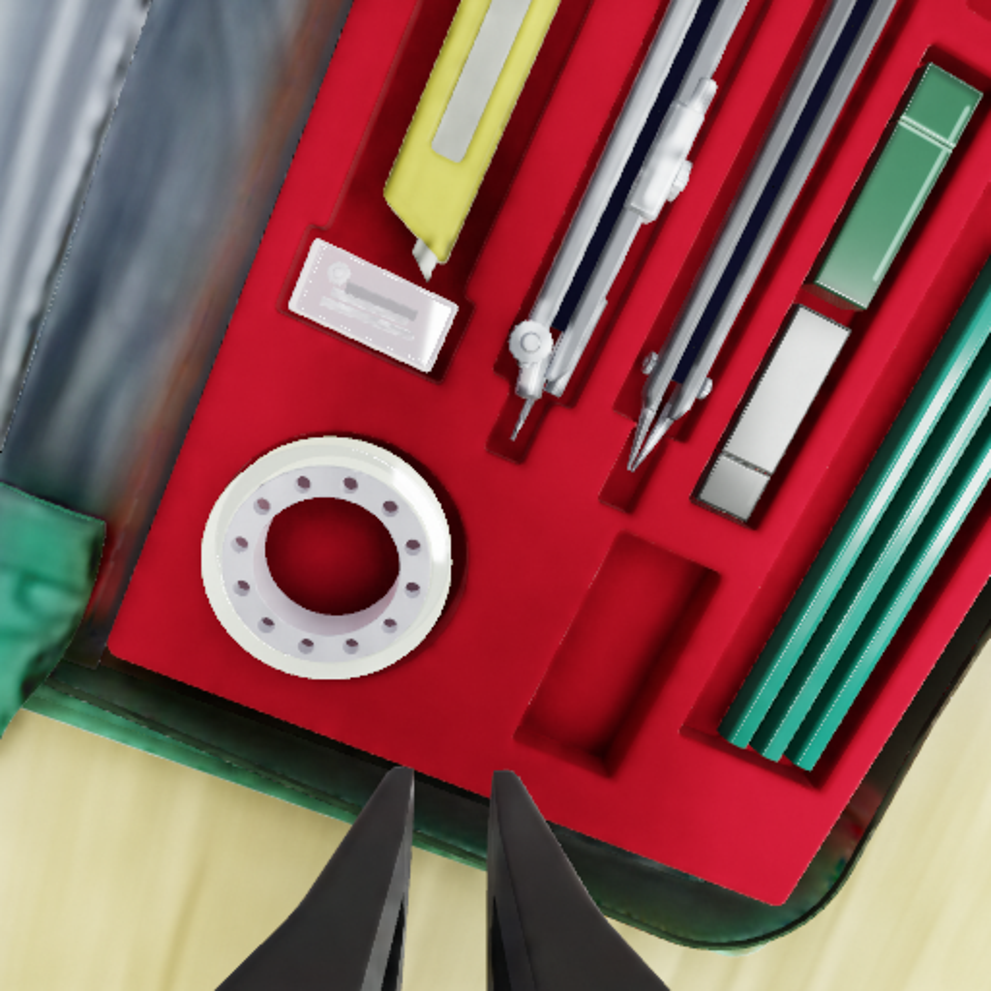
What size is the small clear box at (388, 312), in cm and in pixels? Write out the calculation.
Physical span ≈ 2.6 cm
Edges: (301, 273), (445, 338)
Span in the image = √((445 − 301)² + (338 − 273)²) = 158 px
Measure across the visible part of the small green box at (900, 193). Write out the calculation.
Physical span ≈ 1.2 cm
Edges: (861, 173), (923, 206)
Span in the image = √((923 − 861)² + (206 − 173)²) = 70 px
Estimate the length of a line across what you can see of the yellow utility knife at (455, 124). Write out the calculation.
Physical span ≈ 1.4 cm
Edges: (416, 107), (497, 143)
Span in the image = √((497 − 416)² + (143 − 107)²) = 89 px
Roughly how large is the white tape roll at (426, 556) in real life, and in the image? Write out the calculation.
Physical span ≈ 4.4 cm
Edges: (201, 558), (450, 558)
Span in the image = 450 − 201 = 249 px
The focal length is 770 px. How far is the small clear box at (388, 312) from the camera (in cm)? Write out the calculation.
Distance = focal length × physical span ÷ span in the image = 770 × 2.6 ÷ 158 = 12.7 cm
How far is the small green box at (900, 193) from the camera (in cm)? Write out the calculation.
Distance = focal length × physical span ÷ span in the image = 770 × 1.2 ÷ 70 = 13.2 cm
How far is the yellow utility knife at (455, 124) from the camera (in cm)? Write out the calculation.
Distance = focal length × physical span ÷ span in the image = 770 × 1.4 ÷ 89 = 12.1 cm
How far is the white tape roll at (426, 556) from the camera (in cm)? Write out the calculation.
Distance = focal length × physical span ÷ span in the image = 770 × 4.4 ÷ 249 = 13.6 cm
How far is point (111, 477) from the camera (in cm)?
14.3
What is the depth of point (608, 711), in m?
0.16
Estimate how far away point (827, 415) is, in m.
0.14
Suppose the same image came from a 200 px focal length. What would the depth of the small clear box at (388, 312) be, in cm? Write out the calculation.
Distance = focal length × physical span ÷ span in the image = 200 × 2.6 ÷ 158 = 3.3 cm
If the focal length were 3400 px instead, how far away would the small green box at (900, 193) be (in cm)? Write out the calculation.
Distance = focal length × physical span ÷ span in the image = 3400 × 1.2 ÷ 70 = 58.3 cm
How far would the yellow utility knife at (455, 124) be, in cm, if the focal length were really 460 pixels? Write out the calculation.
Distance = focal length × physical span ÷ span in the image = 460 × 1.4 ÷ 89 = 7.2 cm
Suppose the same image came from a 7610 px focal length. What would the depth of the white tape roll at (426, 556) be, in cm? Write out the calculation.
Distance = focal length × physical span ÷ span in the image = 7610 × 4.4 ÷ 249 = 134.5 cm
